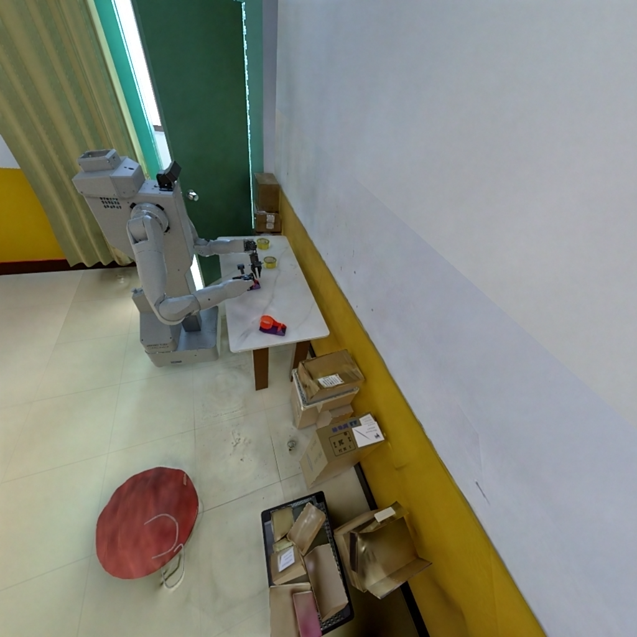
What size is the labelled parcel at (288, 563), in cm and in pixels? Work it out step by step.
Actual size ~ 14.6 cm
Opposite edges: (271, 571), (302, 558)
Apparent size = sqrt((302 - 271)**2 + (571 - 558)**2) = 34 px
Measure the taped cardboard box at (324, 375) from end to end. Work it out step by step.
Actual size ~ 34.6 cm
Opposite edges: (299, 383), (355, 366)
Apparent size = sqrt((355 - 299)**2 + (383 - 366)**2) = 59 px
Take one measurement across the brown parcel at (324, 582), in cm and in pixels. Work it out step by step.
Actual size ~ 13.5 cm
Opposite edges: (311, 586), (340, 578)
Apparent size = sqrt((340 - 311)**2 + (586 - 578)**2) = 30 px
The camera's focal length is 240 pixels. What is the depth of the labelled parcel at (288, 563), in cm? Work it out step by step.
Distance = focal length * actual size / apparent size = 240 * 14.6 / 34 = 103.1 cm
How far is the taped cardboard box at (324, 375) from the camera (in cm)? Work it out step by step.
Distance = focal length * actual size / apparent size = 240 * 34.6 / 59 = 140.7 cm
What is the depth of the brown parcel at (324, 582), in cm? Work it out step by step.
Distance = focal length * actual size / apparent size = 240 * 13.5 / 30 = 108.0 cm
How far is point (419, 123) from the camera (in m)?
0.79
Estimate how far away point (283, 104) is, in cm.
196.2
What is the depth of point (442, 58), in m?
0.69
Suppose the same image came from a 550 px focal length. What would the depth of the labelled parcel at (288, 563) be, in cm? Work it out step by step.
Distance = focal length * actual size / apparent size = 550 * 14.6 / 34 = 236.2 cm
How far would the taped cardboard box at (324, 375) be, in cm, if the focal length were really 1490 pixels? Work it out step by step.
Distance = focal length * actual size / apparent size = 1490 * 34.6 / 59 = 873.8 cm
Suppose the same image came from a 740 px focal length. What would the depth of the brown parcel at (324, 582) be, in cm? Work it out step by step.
Distance = focal length * actual size / apparent size = 740 * 13.5 / 30 = 333.0 cm
